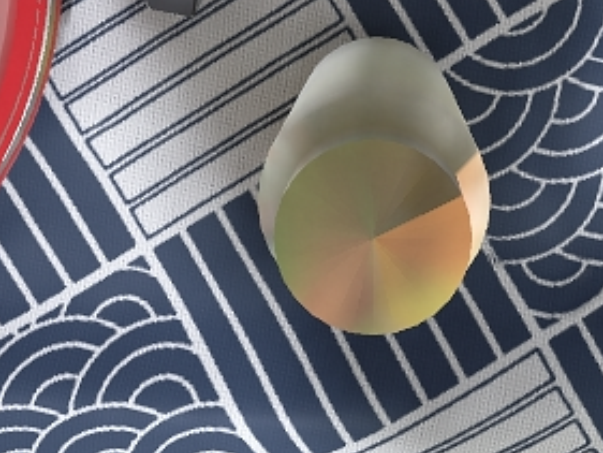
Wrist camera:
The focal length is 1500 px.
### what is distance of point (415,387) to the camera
391 mm

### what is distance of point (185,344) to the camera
398 mm

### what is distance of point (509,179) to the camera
388 mm

